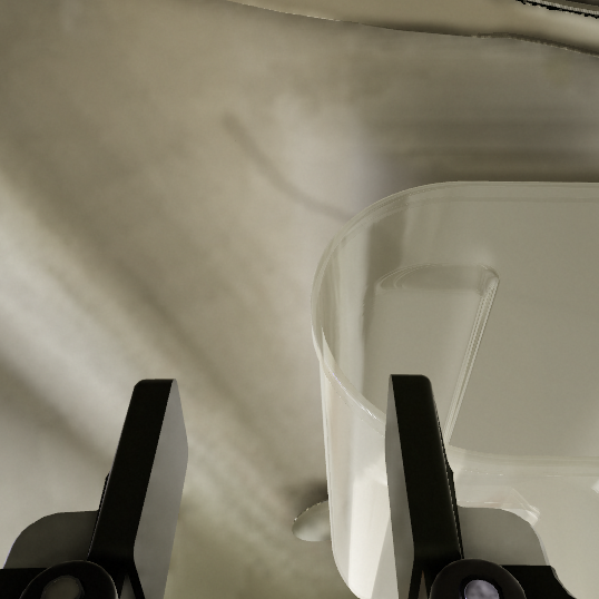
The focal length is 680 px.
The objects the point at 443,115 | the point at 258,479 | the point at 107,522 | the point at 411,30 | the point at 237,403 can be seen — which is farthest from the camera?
the point at 258,479

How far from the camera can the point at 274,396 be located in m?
0.32

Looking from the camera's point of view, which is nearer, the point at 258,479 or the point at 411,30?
the point at 411,30

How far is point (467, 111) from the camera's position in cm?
20.0

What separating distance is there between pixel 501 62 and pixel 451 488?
5.21 inches

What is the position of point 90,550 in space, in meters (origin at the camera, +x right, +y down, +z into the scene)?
(-0.028, 0.034, 0.091)

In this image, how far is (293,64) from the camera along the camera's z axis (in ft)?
0.63

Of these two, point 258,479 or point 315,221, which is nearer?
point 315,221

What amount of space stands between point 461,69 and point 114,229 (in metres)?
0.13

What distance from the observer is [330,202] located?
228 mm

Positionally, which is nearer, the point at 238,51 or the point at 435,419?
the point at 435,419

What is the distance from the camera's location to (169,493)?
0.374ft

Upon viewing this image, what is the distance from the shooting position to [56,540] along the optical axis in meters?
0.10

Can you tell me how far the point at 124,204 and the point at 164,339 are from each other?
72mm

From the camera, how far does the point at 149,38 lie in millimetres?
188

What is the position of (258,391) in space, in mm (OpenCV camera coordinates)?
(-19, 43, 314)

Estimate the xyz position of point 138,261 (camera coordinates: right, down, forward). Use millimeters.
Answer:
(-59, -14, 252)

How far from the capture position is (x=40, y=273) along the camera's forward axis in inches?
9.71

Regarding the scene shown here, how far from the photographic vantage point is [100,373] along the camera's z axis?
0.922 feet

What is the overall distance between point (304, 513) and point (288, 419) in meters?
0.09

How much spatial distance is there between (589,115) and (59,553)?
18.2cm

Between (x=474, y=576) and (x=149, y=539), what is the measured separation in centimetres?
4.7

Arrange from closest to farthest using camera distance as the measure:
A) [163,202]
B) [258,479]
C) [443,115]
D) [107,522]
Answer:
1. [107,522]
2. [443,115]
3. [163,202]
4. [258,479]
